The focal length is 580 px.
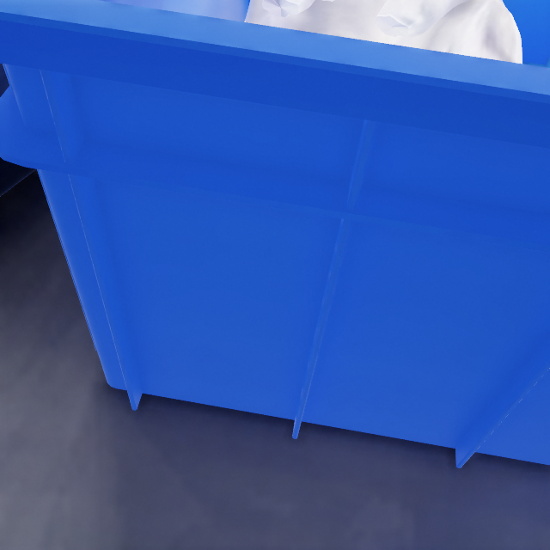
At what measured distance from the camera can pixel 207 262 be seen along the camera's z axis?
0.33 meters

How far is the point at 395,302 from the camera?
32.7 cm

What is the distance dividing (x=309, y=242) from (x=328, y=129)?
0.07 metres

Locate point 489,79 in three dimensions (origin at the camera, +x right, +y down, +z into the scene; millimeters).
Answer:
(75, -69, 203)

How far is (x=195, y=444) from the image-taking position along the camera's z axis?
460 millimetres

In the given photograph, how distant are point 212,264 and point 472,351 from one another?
0.17 meters

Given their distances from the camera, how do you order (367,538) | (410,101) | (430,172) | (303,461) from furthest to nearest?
(303,461)
(367,538)
(430,172)
(410,101)

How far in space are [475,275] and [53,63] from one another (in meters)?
0.22

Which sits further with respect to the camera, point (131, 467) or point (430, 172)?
point (131, 467)

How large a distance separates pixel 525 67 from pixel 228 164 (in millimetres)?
128

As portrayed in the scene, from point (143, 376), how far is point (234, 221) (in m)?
0.20

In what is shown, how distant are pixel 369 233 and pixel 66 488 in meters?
0.31

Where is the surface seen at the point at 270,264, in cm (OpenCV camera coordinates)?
(-0.3, -0.6, 31.8)

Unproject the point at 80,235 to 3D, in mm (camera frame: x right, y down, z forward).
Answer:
(-109, -22, 324)

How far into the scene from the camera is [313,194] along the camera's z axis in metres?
0.26

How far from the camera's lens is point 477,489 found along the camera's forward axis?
454 millimetres

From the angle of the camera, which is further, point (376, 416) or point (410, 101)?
point (376, 416)

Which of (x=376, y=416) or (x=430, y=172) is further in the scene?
(x=376, y=416)

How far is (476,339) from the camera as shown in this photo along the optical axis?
0.34 metres

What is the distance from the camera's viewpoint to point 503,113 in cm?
20.6

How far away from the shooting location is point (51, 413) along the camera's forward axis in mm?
467

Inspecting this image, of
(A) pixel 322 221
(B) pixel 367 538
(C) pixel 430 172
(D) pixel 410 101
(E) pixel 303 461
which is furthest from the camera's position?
(E) pixel 303 461

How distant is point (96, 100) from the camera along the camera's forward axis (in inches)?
9.89
